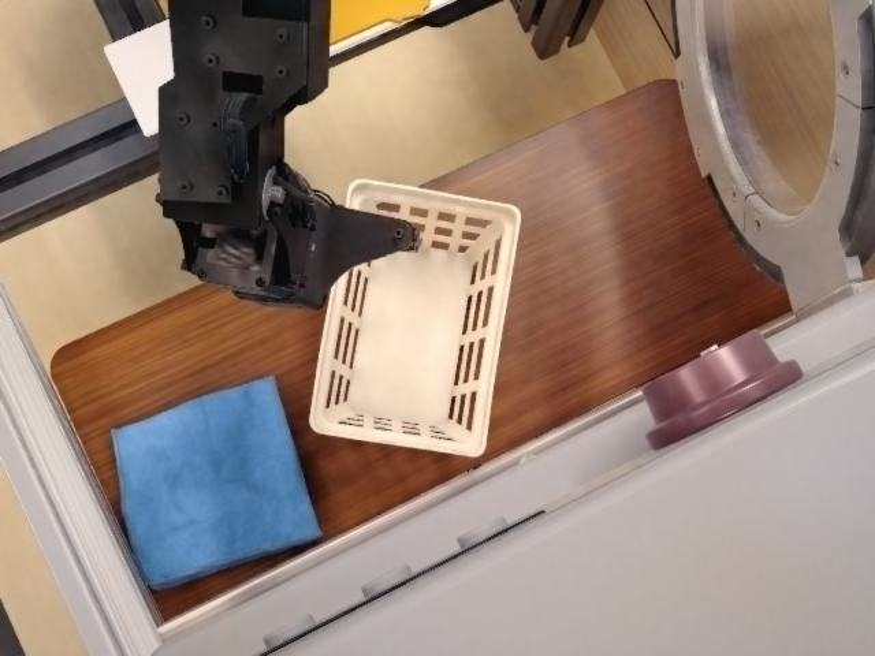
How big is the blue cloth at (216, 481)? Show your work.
True span ≈ 10.5 cm
Opposite edges: (121, 511), (297, 457)
Span in the image = sqrt((297 - 121)^2 + (511 - 457)^2) = 184 px
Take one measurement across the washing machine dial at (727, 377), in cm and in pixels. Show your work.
True span ≈ 3.9 cm
Opposite edges: (652, 416), (775, 354)
Span in the image = sqrt((775 - 652)^2 + (416 - 354)^2) = 138 px
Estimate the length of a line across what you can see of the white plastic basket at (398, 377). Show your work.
True span ≈ 14.7 cm
Opposite edges: (395, 445), (434, 191)
Span in the image = sqrt((434 - 395)^2 + (445 - 191)^2) = 257 px
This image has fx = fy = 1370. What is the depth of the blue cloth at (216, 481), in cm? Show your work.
Distance from the camera = focal length * true span / span in the image = 1370 * 10.5 / 184 = 78.2 cm
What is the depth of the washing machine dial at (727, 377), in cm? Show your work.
Distance from the camera = focal length * true span / span in the image = 1370 * 3.9 / 138 = 38.7 cm
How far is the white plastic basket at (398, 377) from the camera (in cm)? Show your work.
Distance from the camera = focal length * true span / span in the image = 1370 * 14.7 / 257 = 78.4 cm
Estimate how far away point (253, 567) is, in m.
0.799
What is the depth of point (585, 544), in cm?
33.7
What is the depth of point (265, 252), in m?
0.514
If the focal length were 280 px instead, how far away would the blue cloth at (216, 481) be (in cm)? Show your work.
Distance from the camera = focal length * true span / span in the image = 280 * 10.5 / 184 = 16.0 cm
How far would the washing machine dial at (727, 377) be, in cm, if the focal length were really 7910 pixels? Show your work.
Distance from the camera = focal length * true span / span in the image = 7910 * 3.9 / 138 = 223.5 cm
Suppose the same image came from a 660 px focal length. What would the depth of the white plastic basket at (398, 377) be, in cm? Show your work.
Distance from the camera = focal length * true span / span in the image = 660 * 14.7 / 257 = 37.8 cm
